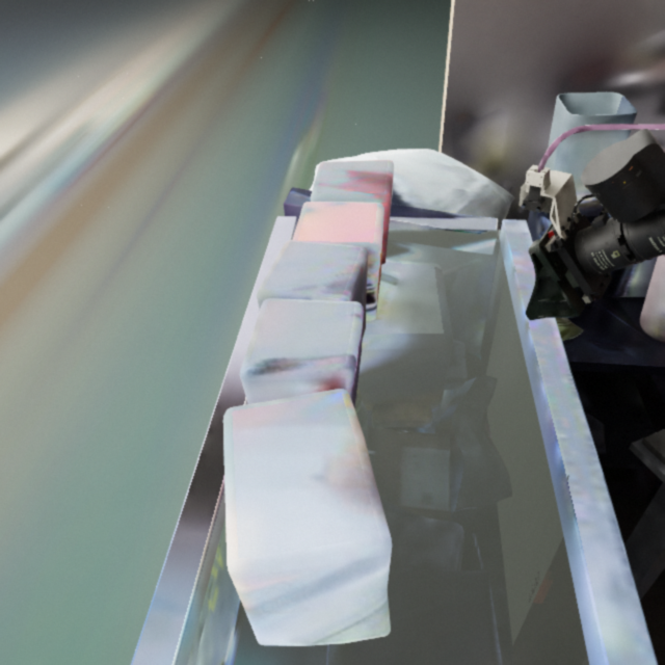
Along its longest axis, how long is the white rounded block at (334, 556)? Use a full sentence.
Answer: The actual length of the white rounded block at (334, 556) is close to 21.3 centimeters.
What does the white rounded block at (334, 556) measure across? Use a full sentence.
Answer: The width of the white rounded block at (334, 556) is about 12.5 centimeters.
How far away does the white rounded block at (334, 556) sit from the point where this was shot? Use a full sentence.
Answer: The depth of the white rounded block at (334, 556) is 41.9 centimeters.
